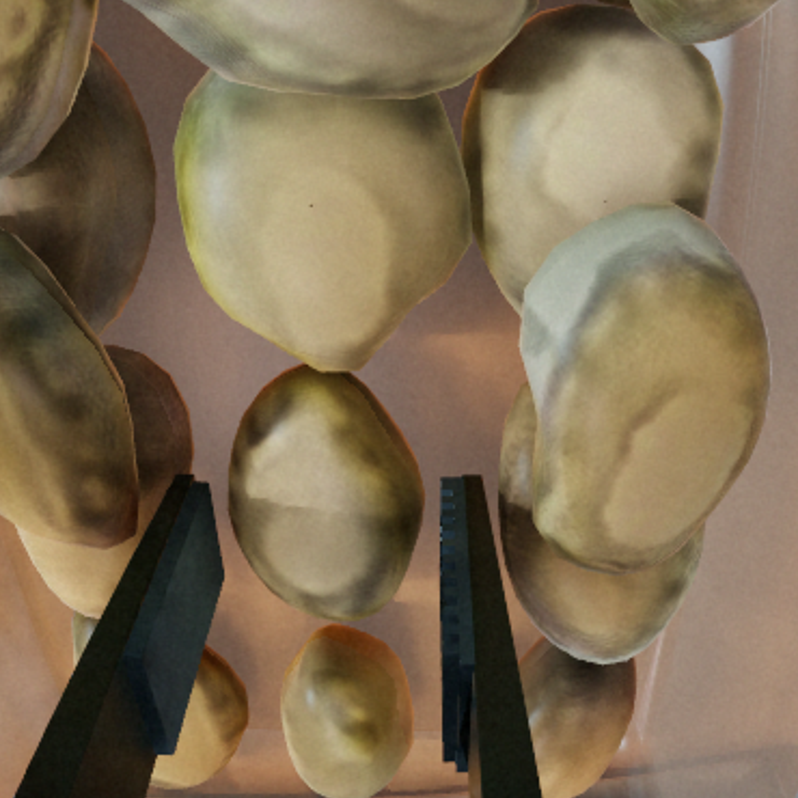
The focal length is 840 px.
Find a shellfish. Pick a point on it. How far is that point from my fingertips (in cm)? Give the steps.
Where the fingertips would meet: pixel (329, 531), depth ≈ 15.4 cm
Shellfish: pixel (311, 436), depth ≈ 13.6 cm
Ahead = object depth − fingertip depth = 13.6 − 15.4 = -1.8 cm
Right of the fingertips ≈ -0.1 cm
Down from the fingertips ≈ -1.8 cm
Total distance = √(ahead² + right² + down²) = √((-1.8)² + (-0.1)² + (-1.8)²) = 2.5 cm
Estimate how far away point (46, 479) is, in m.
0.12
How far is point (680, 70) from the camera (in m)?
0.10
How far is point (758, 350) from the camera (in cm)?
10.9
